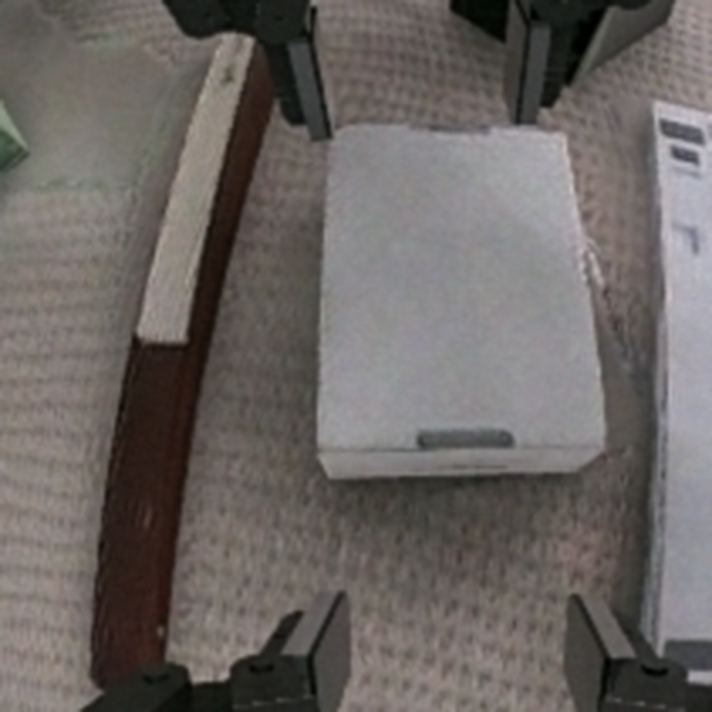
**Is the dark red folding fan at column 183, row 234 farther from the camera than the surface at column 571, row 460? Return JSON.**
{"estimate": true}

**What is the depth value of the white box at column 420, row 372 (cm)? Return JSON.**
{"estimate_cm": 21}

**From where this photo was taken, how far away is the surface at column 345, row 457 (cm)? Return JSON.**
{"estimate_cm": 21}

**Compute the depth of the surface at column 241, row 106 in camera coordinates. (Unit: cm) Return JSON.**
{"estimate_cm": 28}

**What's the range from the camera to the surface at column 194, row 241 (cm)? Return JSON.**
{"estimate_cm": 26}

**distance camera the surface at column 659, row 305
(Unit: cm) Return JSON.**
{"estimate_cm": 25}

